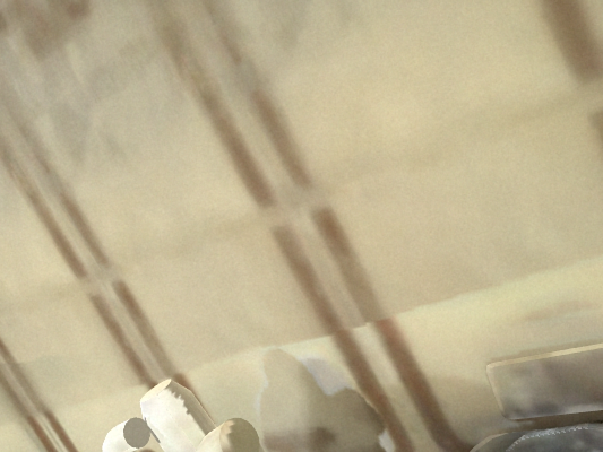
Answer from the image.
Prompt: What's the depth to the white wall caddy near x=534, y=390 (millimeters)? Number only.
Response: 292

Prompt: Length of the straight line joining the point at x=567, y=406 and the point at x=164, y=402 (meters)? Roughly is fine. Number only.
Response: 0.17

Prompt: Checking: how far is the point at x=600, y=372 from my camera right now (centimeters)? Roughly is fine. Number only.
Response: 27

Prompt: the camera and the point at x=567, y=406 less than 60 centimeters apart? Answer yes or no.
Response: yes

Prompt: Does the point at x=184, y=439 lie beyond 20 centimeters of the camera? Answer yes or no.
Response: yes

